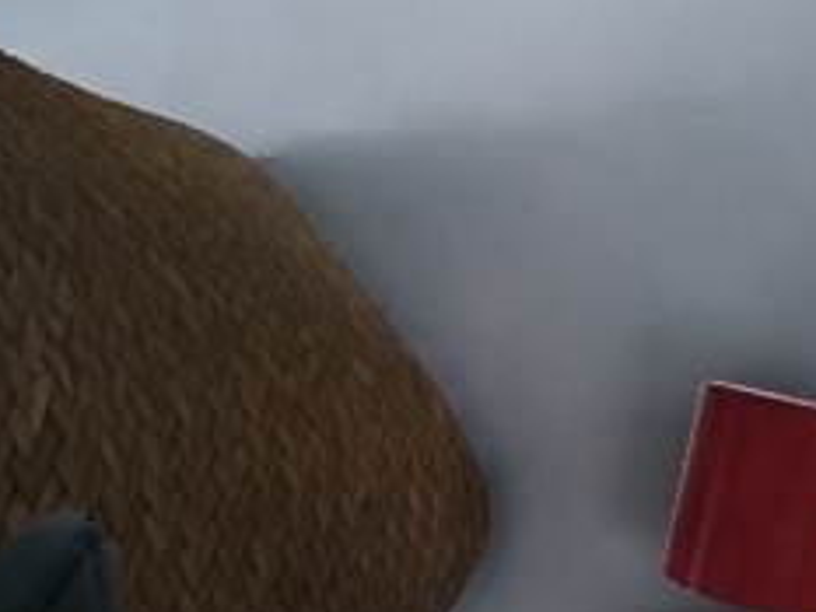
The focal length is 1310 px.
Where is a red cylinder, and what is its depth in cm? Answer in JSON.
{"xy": [789, 487], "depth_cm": 29.9}
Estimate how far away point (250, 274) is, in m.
0.282
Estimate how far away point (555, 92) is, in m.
0.376
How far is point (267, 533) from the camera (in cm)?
25.5
